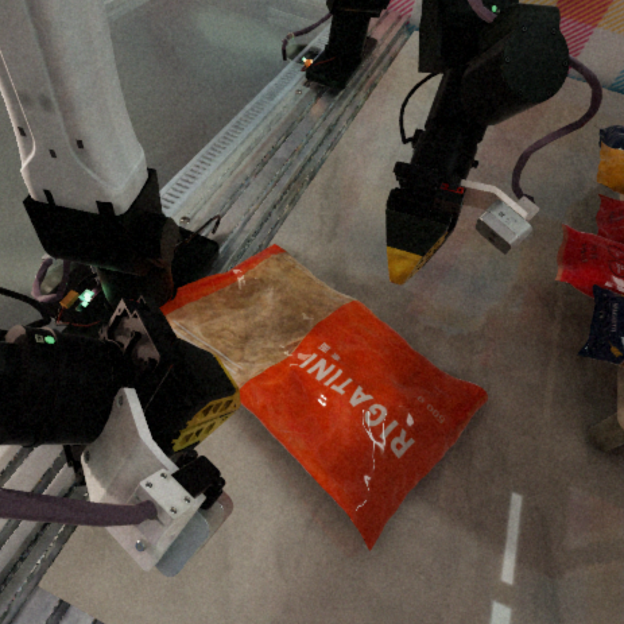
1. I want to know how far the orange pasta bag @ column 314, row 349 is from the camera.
That's 14.5 in.
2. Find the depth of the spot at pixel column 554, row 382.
17.7 in or so.
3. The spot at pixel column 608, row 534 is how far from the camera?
14.2 in from the camera.
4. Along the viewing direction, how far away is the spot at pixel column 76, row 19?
The spot at pixel column 76, row 19 sits about 8.1 in away.
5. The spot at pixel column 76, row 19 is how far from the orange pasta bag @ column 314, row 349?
10.3 in or so.
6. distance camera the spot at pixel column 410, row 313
Roughly 18.8 in from the viewpoint.
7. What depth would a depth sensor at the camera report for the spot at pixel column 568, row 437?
16.2 in.
